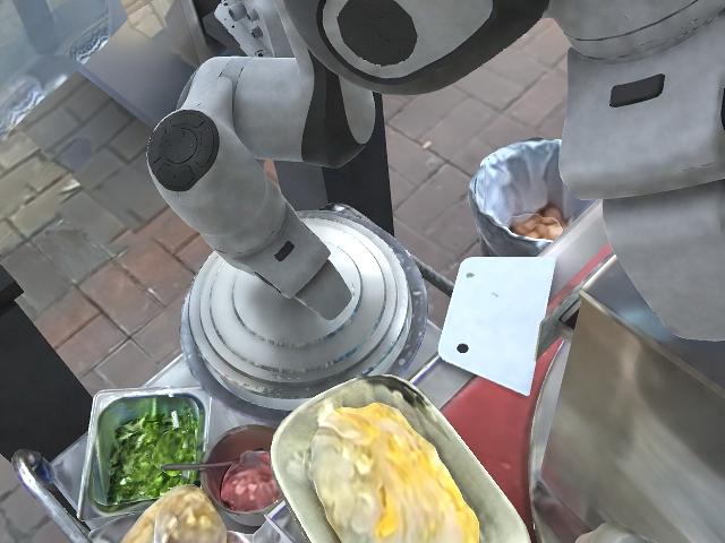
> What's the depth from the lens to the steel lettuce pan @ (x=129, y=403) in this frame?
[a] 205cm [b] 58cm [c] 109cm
c
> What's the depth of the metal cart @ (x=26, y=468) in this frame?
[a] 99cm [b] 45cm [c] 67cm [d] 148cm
a
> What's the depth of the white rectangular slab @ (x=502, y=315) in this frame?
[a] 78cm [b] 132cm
a
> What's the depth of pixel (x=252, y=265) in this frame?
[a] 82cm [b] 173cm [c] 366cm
a
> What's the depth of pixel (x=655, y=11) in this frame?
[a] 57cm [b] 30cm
b
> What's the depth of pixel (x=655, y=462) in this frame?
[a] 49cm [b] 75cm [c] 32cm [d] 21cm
a
